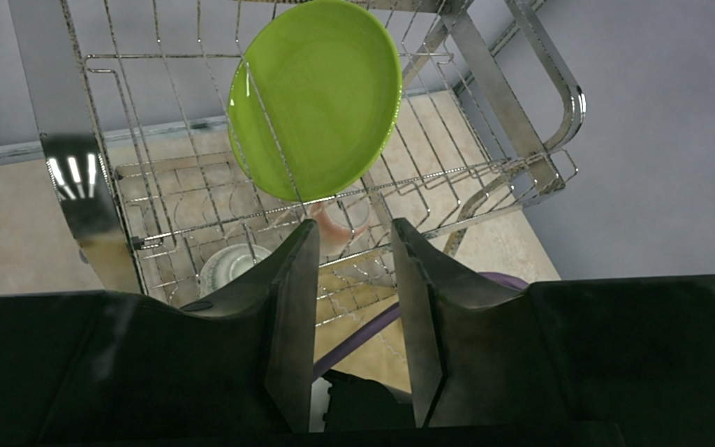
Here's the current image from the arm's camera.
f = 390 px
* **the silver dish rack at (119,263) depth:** 217 mm.
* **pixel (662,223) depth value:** 734 mm.
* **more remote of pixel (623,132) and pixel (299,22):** Pixel (623,132).
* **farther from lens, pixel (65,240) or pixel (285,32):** Pixel (65,240).
